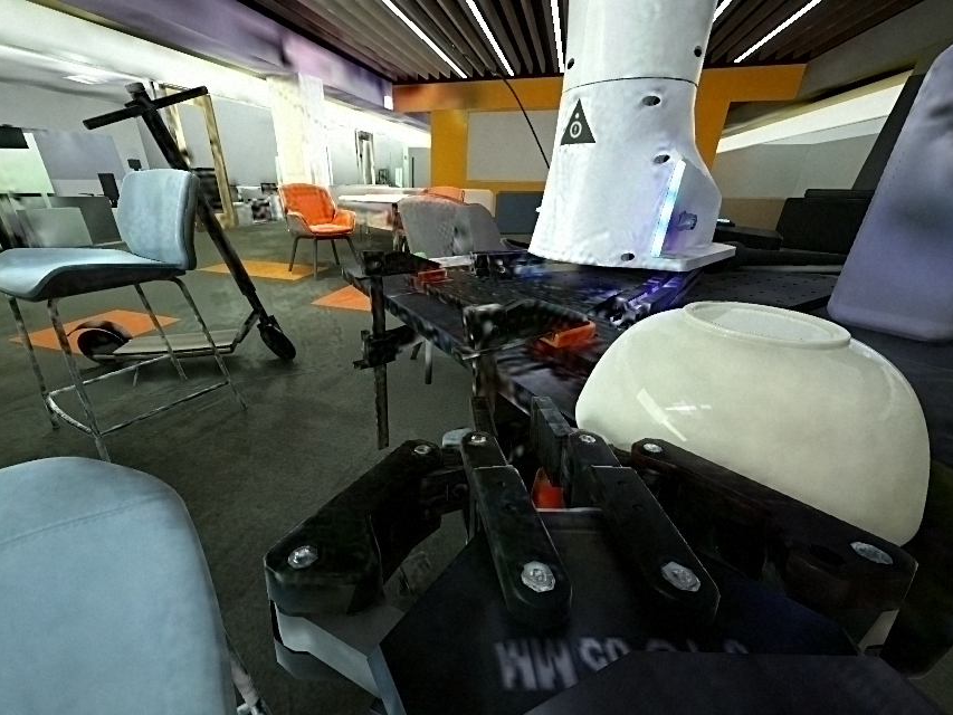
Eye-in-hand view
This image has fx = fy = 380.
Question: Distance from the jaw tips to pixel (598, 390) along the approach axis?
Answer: 1.2cm

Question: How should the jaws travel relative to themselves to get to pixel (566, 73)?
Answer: 8.0cm right, 21.8cm up, 23.1cm forward

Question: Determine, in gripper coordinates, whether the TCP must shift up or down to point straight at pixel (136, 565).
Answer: down

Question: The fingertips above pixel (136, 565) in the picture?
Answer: yes

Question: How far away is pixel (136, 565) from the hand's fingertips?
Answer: 33.6cm

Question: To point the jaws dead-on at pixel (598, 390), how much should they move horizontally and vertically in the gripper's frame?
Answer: 4.5cm right, 0.8cm up

